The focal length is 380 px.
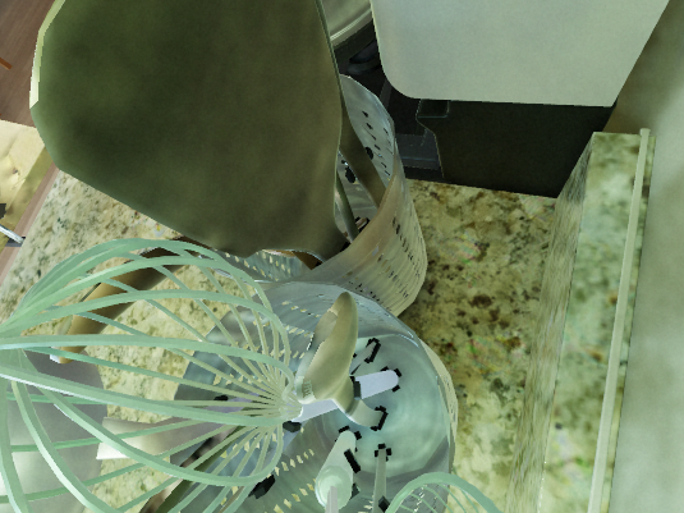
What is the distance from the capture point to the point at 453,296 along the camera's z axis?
324 millimetres

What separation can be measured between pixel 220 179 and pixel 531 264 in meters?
0.290

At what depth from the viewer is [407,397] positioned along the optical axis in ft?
1.014

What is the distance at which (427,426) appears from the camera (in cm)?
29.9

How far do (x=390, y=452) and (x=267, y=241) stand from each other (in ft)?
0.786

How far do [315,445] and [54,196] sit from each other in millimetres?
498

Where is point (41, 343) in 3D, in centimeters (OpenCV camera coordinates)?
(-4.6, 1.3, 5.7)

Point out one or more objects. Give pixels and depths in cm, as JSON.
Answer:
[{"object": "utensil", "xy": [313, 372], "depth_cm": 9.3}, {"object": "dark spatula", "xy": [210, 81], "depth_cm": 7.8}, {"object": "whisk", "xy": [7, 360], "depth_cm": 6.5}]

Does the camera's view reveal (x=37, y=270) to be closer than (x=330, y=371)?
No

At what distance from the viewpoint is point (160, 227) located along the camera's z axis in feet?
1.458

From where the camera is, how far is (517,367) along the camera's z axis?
0.967 ft

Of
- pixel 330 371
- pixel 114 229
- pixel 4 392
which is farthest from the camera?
pixel 114 229

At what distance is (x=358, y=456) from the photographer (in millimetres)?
307

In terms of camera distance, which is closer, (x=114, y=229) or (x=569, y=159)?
(x=569, y=159)

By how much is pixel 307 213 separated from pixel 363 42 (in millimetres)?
268

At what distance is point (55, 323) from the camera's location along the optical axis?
448 mm

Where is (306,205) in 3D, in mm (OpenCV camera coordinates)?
(-13, -19, 141)

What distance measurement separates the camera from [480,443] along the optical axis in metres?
0.288
